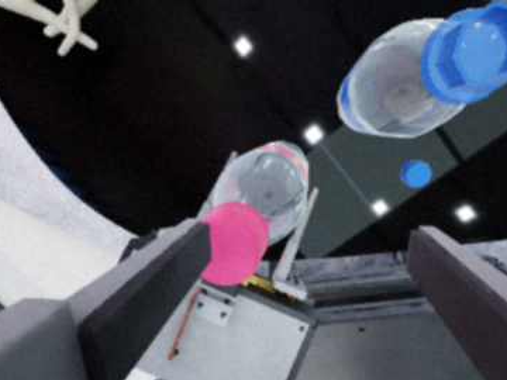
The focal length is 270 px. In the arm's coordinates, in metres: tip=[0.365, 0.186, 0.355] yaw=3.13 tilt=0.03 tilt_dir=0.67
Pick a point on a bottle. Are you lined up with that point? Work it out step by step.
Bottle: pixel (458, 71)
Spot straight below the gripper: (310, 153)
Error right in the picture ≈ 0.046 m
Error up in the picture ≈ 0.052 m
Picture right, in the arm's axes = (cos(yaw), sin(yaw)) = (cos(3.13), sin(3.13)) = (-1.000, 0.012)
Picture up, in the arm's axes = (-sin(yaw), cos(yaw)) = (-0.012, -1.000)
Move = error right × picture right + error up × picture up = 0.046 × (-1.000, 0.012) + 0.052 × (-0.012, -1.000) = (-0.047, -0.051) m
New position = tip + move = (0.365, 0.186) + (-0.047, -0.051) = (0.318, 0.135) m
Distance to move = √((-0.047)² + (-0.051)²) = 0.069 m
Lined up (within 0.02 m)? 0.069 ≥ 0.02, so no
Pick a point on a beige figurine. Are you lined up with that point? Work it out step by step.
Beige figurine: pixel (41, 13)
Spot straight below the gripper: (310, 153)
Error right in the picture ≈ -0.283 m
Error up in the picture ≈ 0.141 m
Picture right, in the arm's axes = (cos(yaw), sin(yaw)) = (cos(3.13), sin(3.13)) = (-1.000, 0.012)
Picture up, in the arm's axes = (-sin(yaw), cos(yaw)) = (-0.012, -1.000)
Move = error right × picture right + error up × picture up = -0.283 × (-1.000, 0.012) + 0.141 × (-0.012, -1.000) = (0.281, -0.144) m
New position = tip + move = (0.365, 0.186) + (0.281, -0.144) = (0.646, 0.042) m
Distance to move = √(0.281² + (-0.144)²) = 0.316 m
Lined up (within 0.02 m)? 0.316 ≥ 0.02, so no
